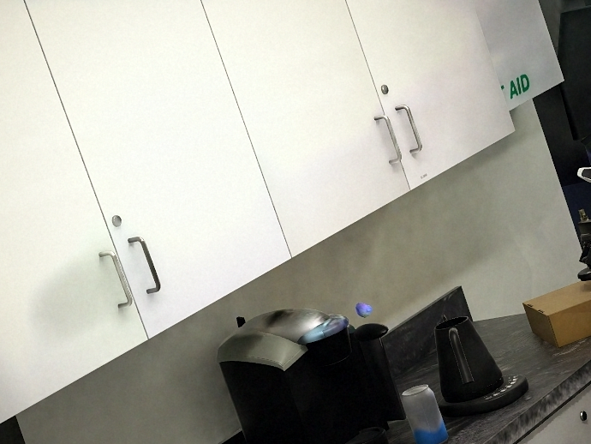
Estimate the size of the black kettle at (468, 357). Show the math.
Real span ~ 18.3 cm
Opposite edges: (464, 316), (473, 399)
Span in pixels = sqrt((473 - 464)**2 + (399 - 316)**2) = 83 px
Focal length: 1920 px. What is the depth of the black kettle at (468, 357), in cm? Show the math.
Distance from the camera = focal length * real span / span in pixels = 1920 * 18.3 / 83 = 423.3 cm
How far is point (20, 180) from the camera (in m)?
3.40
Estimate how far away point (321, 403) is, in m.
4.01
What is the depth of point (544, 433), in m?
3.98
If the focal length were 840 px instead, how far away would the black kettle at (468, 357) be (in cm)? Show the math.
Distance from the camera = focal length * real span / span in pixels = 840 * 18.3 / 83 = 185.2 cm
